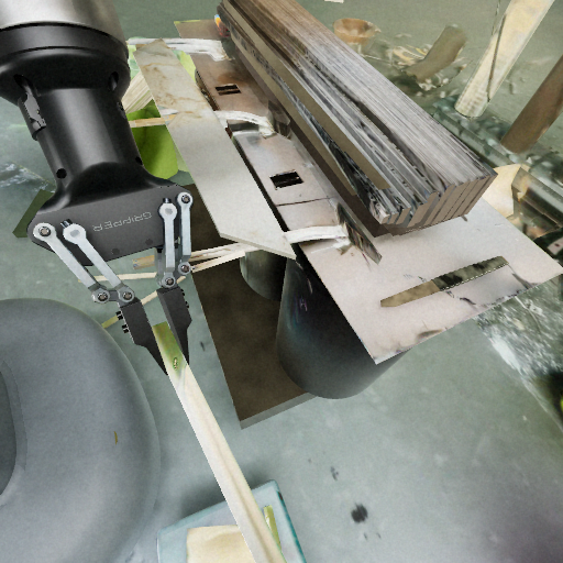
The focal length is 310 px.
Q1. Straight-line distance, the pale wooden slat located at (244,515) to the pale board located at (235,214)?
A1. 10.7 in

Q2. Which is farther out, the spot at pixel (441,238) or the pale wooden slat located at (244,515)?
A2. the spot at pixel (441,238)

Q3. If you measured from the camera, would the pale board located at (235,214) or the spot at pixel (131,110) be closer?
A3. the pale board located at (235,214)

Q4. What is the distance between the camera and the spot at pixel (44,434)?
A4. 18.7 in

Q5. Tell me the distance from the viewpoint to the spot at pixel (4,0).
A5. 5.4 in

